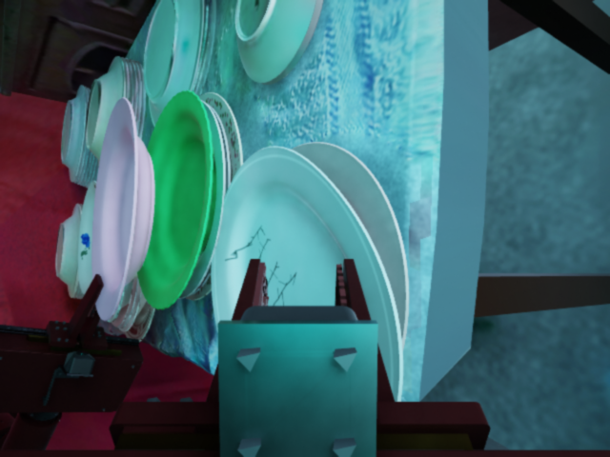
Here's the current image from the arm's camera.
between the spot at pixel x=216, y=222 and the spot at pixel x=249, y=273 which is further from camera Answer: the spot at pixel x=216, y=222
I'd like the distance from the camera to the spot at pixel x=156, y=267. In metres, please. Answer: about 0.518 metres
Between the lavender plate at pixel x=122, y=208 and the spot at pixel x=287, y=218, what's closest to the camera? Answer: the spot at pixel x=287, y=218
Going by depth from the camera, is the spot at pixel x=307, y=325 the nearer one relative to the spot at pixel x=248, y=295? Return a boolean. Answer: true
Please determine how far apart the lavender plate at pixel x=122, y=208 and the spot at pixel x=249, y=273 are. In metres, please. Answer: about 0.409 metres
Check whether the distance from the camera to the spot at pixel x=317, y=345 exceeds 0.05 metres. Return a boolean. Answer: true
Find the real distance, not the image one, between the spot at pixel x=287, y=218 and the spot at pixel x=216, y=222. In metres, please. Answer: about 0.099 metres
